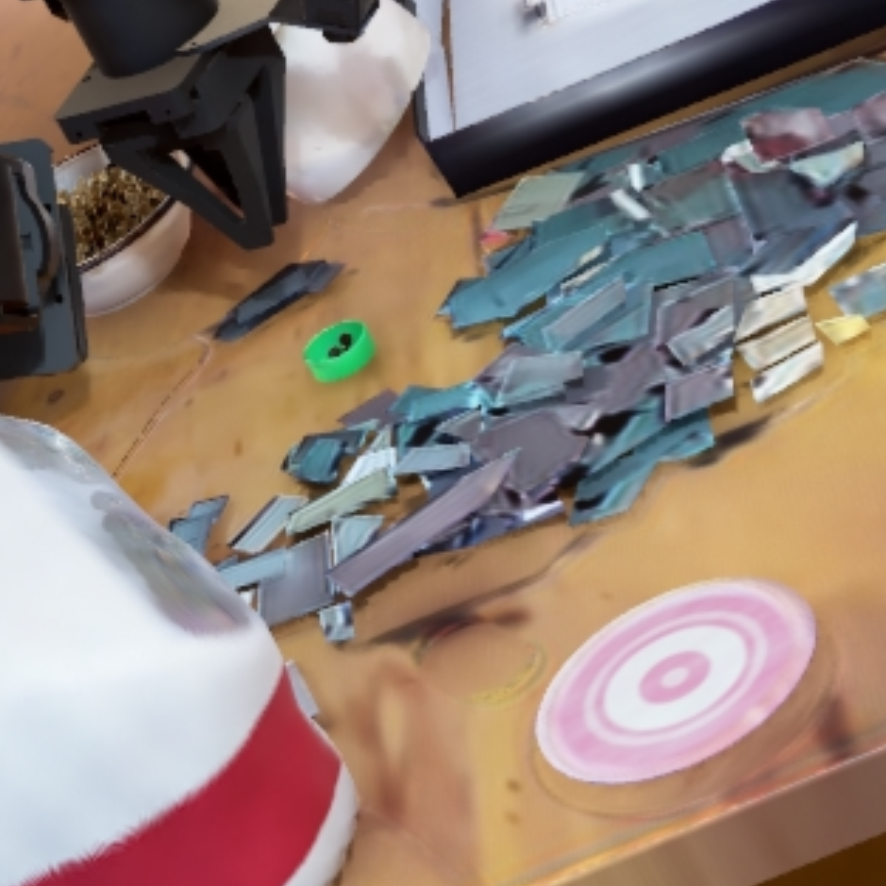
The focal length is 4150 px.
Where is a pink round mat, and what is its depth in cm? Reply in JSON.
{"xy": [652, 658], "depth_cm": 147.7}
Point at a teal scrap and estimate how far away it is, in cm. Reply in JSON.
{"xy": [556, 267], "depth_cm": 173.4}
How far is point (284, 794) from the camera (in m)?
1.429
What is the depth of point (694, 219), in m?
1.714
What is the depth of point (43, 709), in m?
1.370
